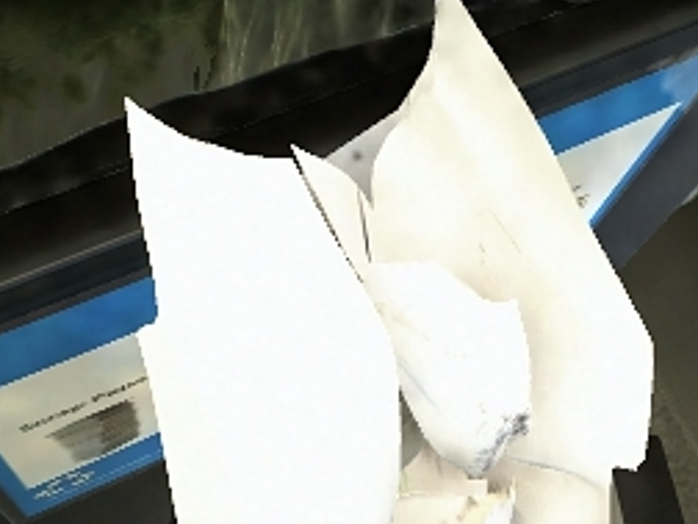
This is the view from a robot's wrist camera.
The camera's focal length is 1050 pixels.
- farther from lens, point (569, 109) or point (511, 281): Point (569, 109).
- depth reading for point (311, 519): 9.8 centimeters.
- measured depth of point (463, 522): 11.8 centimeters.
